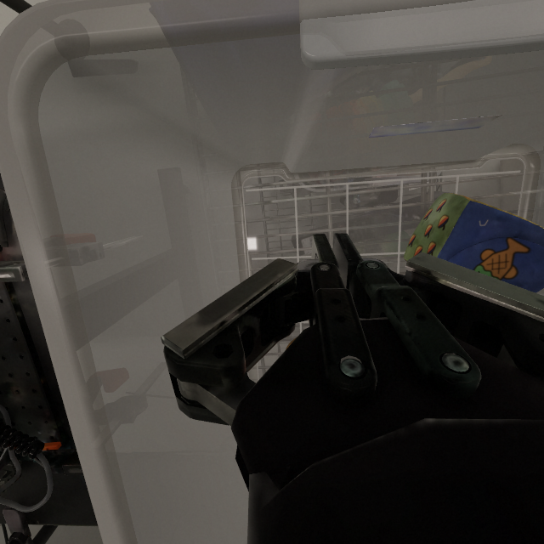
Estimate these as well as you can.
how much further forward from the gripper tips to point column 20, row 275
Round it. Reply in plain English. The fingertips would come level with point column 20, row 275 after a forward move of 0.12 m.
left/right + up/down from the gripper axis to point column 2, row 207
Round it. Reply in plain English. The alignment correction needed for point column 2, row 207 in gripper coordinates is 0.33 m left and 0.03 m down.
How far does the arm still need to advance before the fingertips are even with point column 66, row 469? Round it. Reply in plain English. The approach depth from the fingertips to point column 66, row 469 is about 0.06 m.
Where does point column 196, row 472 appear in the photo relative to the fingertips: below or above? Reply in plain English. Point column 196, row 472 appears below the fingertips in the photo.
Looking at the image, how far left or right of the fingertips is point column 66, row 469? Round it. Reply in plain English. The left/right displacement of point column 66, row 469 relative to the tool tip is 0.29 m left.
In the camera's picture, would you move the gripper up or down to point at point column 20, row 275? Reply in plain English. For the fingers to point right at point column 20, row 275, the wrist-cam view says move down.
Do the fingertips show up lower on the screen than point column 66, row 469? No.
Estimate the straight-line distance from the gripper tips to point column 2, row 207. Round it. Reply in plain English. From the fingertips, the distance to point column 2, row 207 comes to 0.38 m.
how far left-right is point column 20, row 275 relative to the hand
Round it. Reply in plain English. I need to move sideways to line up with point column 20, row 275, and the move is 0.29 m left.
